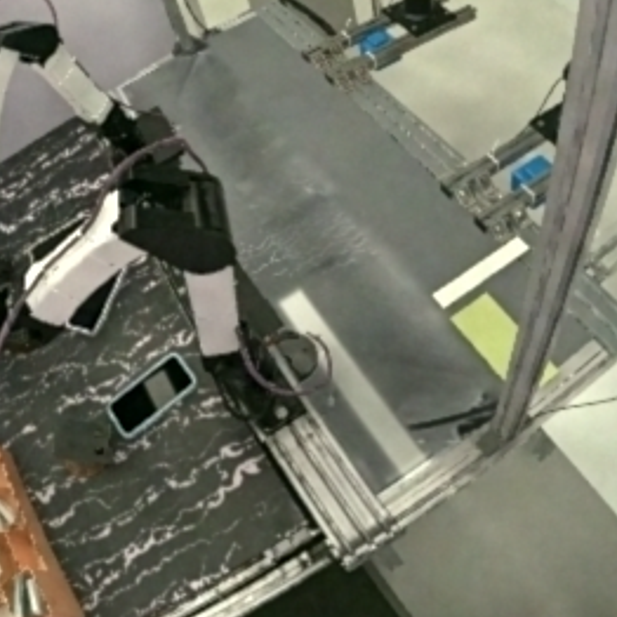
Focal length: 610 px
Camera distance of the phone at (158, 396)?
A: 954 millimetres B: 565 millimetres
Answer:
A
Please verify whether the lens is less than 1000 millimetres from the point at (208, 220).
A: No B: Yes
Answer:
B
What depth does the camera see the point at (467, 319) at?
A: 113 millimetres B: 458 millimetres C: 227 millimetres D: 922 millimetres
Answer:
D
For the point at (50, 107) and the point at (526, 220), how much farther from the camera is the first?
A: 1494 millimetres B: 902 millimetres C: 328 millimetres D: 544 millimetres
Answer:
C
In the actual world, the point at (208, 220) is how far from the phone at (158, 396)?
A: 650 millimetres B: 939 millimetres C: 1356 millimetres D: 450 millimetres
Answer:
D
Is the point at (462, 253) set back farther from the camera than the point at (267, 50)?
A: No B: Yes
Answer:
A
Distance of the point at (526, 220) relative to the point at (64, 220)?
A: 602 millimetres B: 916 millimetres
Answer:
B
How far is the point at (467, 319) from the point at (267, 50)?
A: 834 millimetres B: 445 millimetres C: 1562 millimetres
Answer:
A
